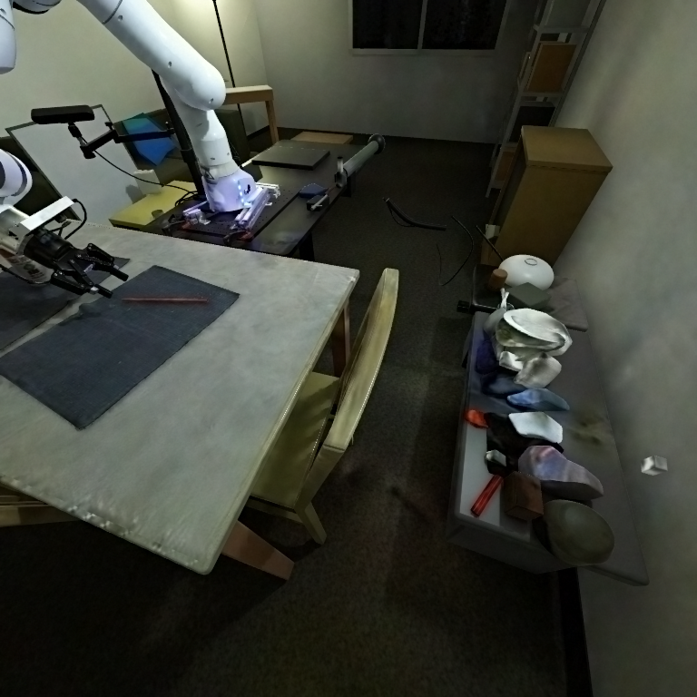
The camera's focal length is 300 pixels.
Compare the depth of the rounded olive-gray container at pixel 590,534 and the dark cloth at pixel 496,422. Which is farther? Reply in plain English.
Checking the rounded olive-gray container at pixel 590,534 against the dark cloth at pixel 496,422, the farther from the camera turns out to be the dark cloth.

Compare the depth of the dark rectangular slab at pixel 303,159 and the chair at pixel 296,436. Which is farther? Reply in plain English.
Checking the dark rectangular slab at pixel 303,159 against the chair at pixel 296,436, the farther from the camera turns out to be the dark rectangular slab.

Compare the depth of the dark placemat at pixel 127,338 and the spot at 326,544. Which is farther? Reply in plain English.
Checking the dark placemat at pixel 127,338 against the spot at 326,544, the farther from the camera turns out to be the spot at 326,544.

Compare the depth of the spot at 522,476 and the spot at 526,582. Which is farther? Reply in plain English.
Checking the spot at 522,476 against the spot at 526,582, the farther from the camera turns out to be the spot at 526,582.

